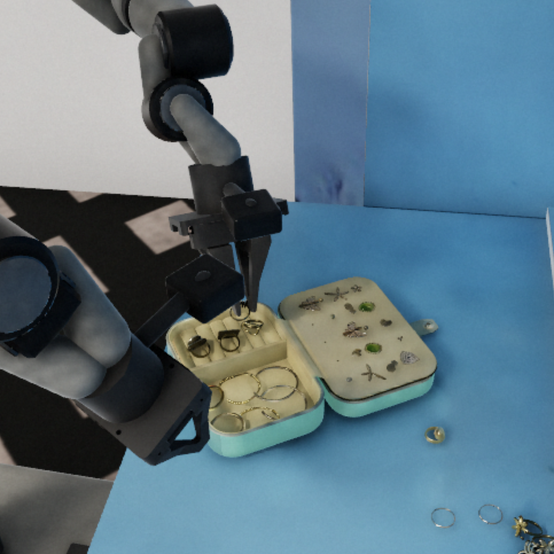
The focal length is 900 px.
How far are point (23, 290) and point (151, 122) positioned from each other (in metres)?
0.333

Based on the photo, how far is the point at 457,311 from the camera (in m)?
0.933

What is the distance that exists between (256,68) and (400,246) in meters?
1.151

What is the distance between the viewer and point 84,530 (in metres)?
1.317

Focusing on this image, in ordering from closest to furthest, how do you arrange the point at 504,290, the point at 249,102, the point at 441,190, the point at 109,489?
the point at 504,290, the point at 441,190, the point at 109,489, the point at 249,102

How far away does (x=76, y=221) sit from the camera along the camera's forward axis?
226.6 centimetres

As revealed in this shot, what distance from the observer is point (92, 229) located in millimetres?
2237

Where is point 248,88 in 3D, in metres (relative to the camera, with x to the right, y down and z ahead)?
(-0.067, -0.439, 2.105)

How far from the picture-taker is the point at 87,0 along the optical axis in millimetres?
1000

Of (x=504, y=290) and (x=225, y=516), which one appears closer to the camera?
(x=225, y=516)

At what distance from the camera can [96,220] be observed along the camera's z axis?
89.25 inches

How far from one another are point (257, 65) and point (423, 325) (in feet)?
4.215

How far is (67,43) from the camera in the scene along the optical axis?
6.914ft

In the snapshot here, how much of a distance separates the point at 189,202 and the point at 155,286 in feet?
1.117

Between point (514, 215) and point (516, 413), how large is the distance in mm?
314

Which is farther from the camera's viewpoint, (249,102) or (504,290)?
(249,102)

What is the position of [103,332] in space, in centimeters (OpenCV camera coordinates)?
(-10.9, 3.5, 57.0)

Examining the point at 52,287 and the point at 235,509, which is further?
the point at 235,509

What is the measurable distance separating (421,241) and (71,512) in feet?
2.253

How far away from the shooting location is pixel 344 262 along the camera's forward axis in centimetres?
100.2

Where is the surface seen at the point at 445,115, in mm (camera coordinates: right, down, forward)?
(185, -178, 994)

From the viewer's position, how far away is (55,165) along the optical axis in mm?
2336

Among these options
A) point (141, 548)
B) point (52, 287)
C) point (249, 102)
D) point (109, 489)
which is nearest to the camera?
point (52, 287)
